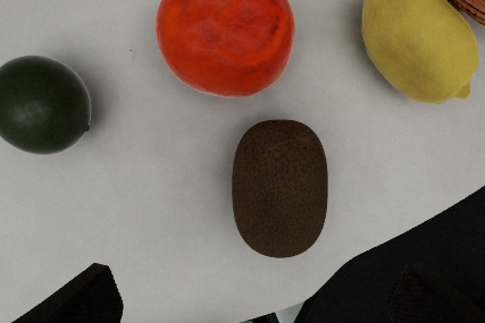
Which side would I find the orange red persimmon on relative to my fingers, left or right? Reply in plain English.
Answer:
The orange red persimmon is positioned to the gripper's left.
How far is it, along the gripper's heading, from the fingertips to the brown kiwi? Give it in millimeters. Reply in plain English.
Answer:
The along-axis distance from the fingertips to the brown kiwi works out to 61 mm.
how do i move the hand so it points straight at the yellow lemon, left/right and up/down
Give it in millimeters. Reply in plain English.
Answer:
To point right at the yellow lemon, I need to shift 82 mm to the right and 80 mm up.
